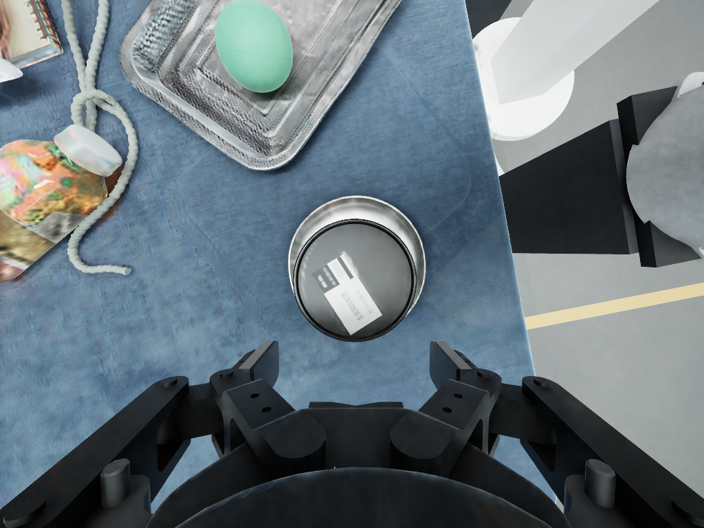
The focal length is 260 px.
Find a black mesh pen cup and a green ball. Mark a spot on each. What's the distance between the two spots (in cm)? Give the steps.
Black mesh pen cup: pixel (346, 276), depth: about 17.4 cm
Green ball: pixel (249, 51), depth: about 20.7 cm
Gap in the image plane: about 19.2 cm
Depth gap = 20.7 - 17.4 = 3.3 cm
Straight-line distance = sqrt(gap in the image plane^2 + depth gap^2) = sqrt(19.2^2 + 3.3^2) = 19.5 cm
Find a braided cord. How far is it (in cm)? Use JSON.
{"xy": [89, 96], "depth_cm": 24.1}
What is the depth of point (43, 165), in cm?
21.1
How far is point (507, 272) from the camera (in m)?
0.27
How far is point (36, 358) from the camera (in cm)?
27.5
